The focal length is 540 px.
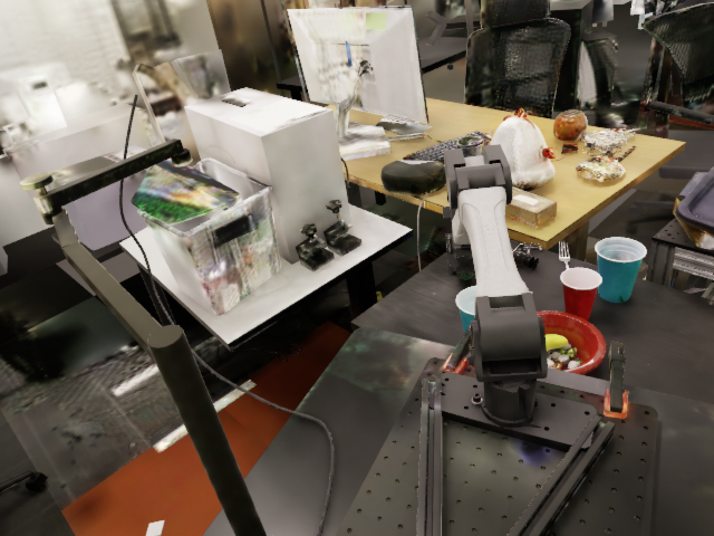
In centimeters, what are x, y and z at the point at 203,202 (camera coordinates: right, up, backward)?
(-41.3, 17.6, -145.9)

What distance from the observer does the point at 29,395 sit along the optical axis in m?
2.297

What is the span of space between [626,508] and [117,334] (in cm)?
245.6

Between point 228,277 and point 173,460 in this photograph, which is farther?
point 173,460

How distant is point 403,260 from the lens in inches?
108.93

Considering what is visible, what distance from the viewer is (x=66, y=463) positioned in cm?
195.8

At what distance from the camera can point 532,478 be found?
0.626 m

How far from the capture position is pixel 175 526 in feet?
5.532

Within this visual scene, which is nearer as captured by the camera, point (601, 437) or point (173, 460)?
point (601, 437)

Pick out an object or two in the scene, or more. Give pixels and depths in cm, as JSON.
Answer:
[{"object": "red cup", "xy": [579, 295], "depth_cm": 107.1}, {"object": "clear bin", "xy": [237, 246], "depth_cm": 145.7}, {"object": "black clamps", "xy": [312, 258], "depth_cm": 160.9}, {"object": "teal cup", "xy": [616, 251], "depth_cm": 116.7}, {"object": "rounded black case", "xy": [408, 178], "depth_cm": 163.8}, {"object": "white monitor", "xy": [387, 53], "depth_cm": 178.1}]

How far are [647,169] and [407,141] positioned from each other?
842 mm

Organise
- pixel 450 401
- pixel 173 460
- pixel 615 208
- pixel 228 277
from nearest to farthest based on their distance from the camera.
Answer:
pixel 450 401
pixel 228 277
pixel 173 460
pixel 615 208

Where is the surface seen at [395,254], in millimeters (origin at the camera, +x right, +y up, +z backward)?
(201, 73, -2830)

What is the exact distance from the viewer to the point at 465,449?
670mm

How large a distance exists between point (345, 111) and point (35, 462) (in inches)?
68.48

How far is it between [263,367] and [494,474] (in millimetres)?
1701

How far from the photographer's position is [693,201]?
116.5 centimetres

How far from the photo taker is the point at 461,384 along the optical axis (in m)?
0.735
